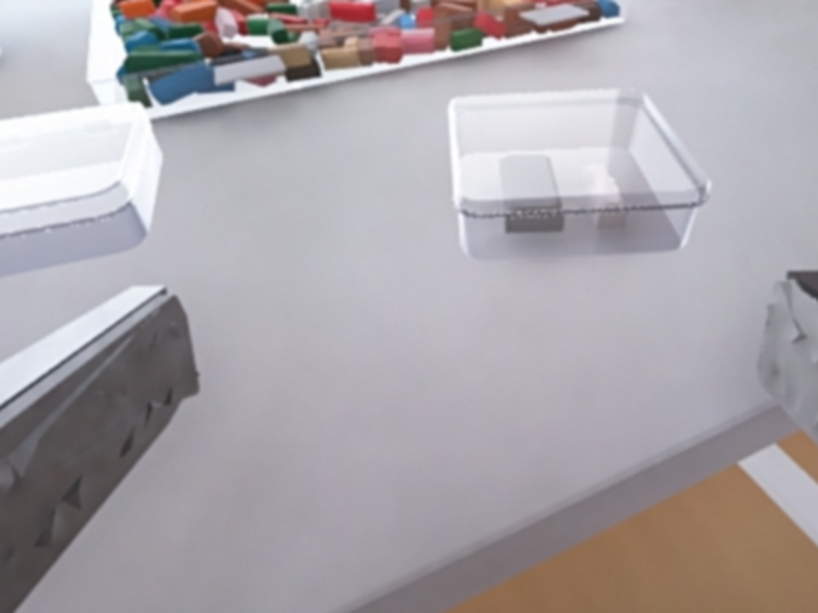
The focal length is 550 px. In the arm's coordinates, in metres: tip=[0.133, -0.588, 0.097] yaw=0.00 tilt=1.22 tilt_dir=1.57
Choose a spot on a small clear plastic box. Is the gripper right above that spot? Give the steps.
Small clear plastic box: pixel (620, 202)
Spot straight below the gripper: (476, 457)
Error right in the image ~ 0.032 m
Error up in the image ~ 0.049 m
Image right, in the arm's axes = (cos(yaw), sin(yaw)) = (cos(0.00), sin(0.00)) = (1.000, 0.000)
Image up, in the arm's axes = (-sin(yaw), cos(yaw)) = (0.000, 1.000)
Move = error right * image right + error up * image up = 0.032 * (1.000, 0.000) + 0.049 * (0.000, 1.000) = (0.032, 0.049) m
Target = tip + move = (0.133, -0.588) + (0.032, 0.049) = (0.165, -0.539) m
Distance to move = sqrt(0.032**2 + 0.049**2) = 0.059 m
Lined up (within 0.02 m)? 0.059 >= 0.02, so no
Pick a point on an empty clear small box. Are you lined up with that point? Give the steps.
Empty clear small box: pixel (56, 165)
Spot straight below the gripper: (476, 457)
Error right in the image ~ -0.102 m
Error up in the image ~ 0.070 m
Image right, in the arm's axes = (cos(yaw), sin(yaw)) = (cos(0.00), sin(0.00)) = (1.000, 0.000)
Image up, in the arm's axes = (-sin(yaw), cos(yaw)) = (0.000, 1.000)
Move = error right * image right + error up * image up = -0.102 * (1.000, 0.000) + 0.070 * (0.000, 1.000) = (-0.102, 0.070) m
Target = tip + move = (0.133, -0.588) + (-0.102, 0.070) = (0.031, -0.518) m
Distance to move = sqrt((-0.102)**2 + 0.070**2) = 0.124 m
Lined up (within 0.02 m)? 0.124 >= 0.02, so no
